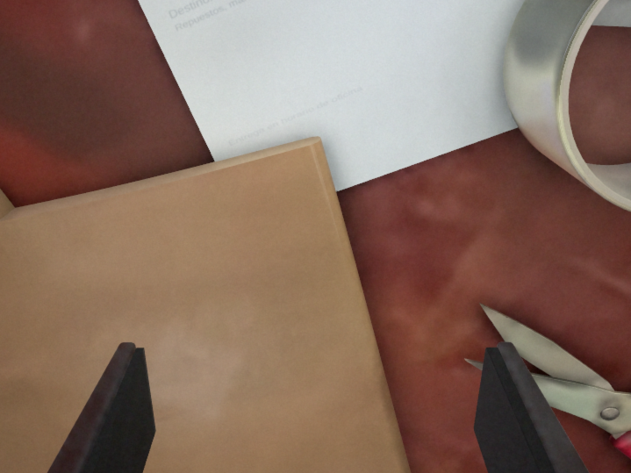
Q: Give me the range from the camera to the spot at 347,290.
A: Roughly 250 millimetres from the viewpoint.
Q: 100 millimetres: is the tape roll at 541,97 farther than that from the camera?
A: yep
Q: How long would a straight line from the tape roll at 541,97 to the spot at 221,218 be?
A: It comes to 120 millimetres.
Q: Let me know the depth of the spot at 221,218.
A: About 236 millimetres from the camera.
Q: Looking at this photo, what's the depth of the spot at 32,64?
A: Approximately 230 millimetres.
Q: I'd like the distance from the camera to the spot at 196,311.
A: Approximately 250 millimetres.
